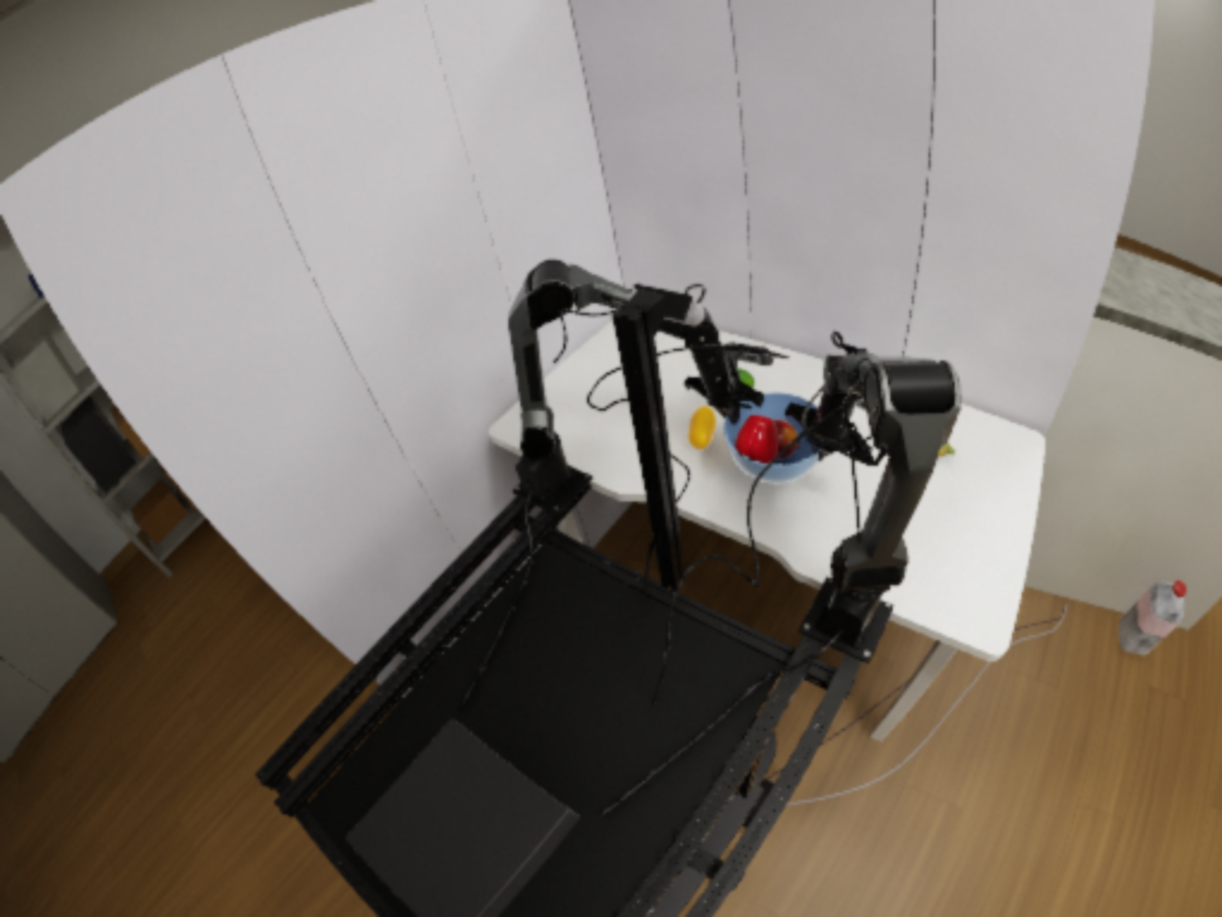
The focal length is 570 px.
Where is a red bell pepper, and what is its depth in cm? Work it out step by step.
Pixel: (764, 438)
Opposite edges: (756, 415), (756, 460)
Size in the image = 460 - 415 = 45 px
True size: about 8.1 cm
Distance = focal length * true size / size in the image = 570 * 8.1 / 45 = 102.6 cm
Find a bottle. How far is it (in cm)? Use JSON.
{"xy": [1146, 614], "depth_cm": 114.6}
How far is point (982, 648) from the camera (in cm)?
76.2
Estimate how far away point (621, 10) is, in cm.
98.1
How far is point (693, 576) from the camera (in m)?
1.835
